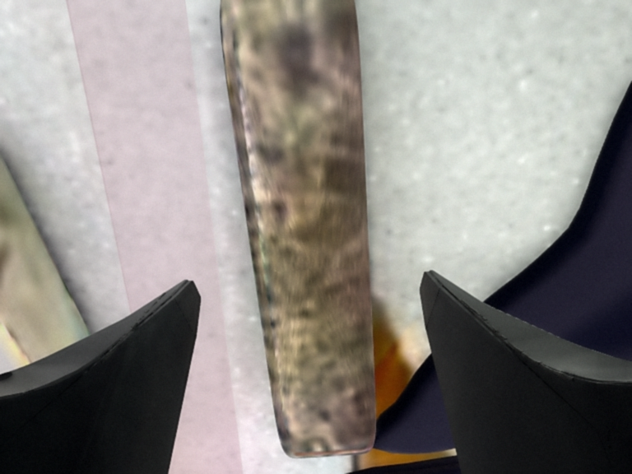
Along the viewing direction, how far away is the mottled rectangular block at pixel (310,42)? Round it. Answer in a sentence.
Its depth is about 17 cm.

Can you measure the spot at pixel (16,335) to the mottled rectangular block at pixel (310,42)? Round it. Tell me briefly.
Best guess: 18 cm.

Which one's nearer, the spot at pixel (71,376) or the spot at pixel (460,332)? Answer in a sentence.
It looks like the spot at pixel (71,376) is nearer.

